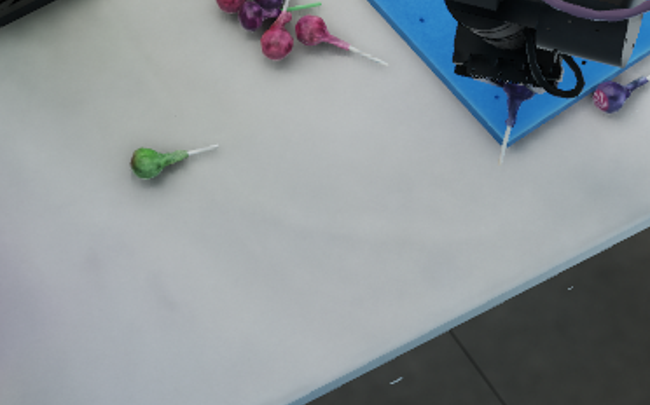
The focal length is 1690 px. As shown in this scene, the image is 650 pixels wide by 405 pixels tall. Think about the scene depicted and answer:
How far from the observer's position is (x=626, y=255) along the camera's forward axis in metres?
2.197

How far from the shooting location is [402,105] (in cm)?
141.4

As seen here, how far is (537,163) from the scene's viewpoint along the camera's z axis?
139.8 centimetres

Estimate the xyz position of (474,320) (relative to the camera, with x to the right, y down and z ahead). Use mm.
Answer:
(187, 148, 2141)

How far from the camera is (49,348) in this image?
1293 mm

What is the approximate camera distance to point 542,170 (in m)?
1.396

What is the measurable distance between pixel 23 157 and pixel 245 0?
234 mm

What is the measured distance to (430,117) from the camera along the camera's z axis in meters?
1.411

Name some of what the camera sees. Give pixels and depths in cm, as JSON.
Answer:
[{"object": "green lollipop", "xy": [149, 163], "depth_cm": 134.5}, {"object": "purple lollipop", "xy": [607, 98], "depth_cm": 140.6}, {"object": "pink lollipop", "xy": [282, 46], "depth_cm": 140.6}]

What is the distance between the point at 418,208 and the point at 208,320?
0.196 metres

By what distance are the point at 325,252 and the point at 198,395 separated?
0.518ft

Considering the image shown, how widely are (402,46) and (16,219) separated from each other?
14.16 inches

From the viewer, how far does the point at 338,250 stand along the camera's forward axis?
134.9 cm

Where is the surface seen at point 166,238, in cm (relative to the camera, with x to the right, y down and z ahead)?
(-12.6, 2.9, 134.3)

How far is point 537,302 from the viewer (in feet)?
7.080
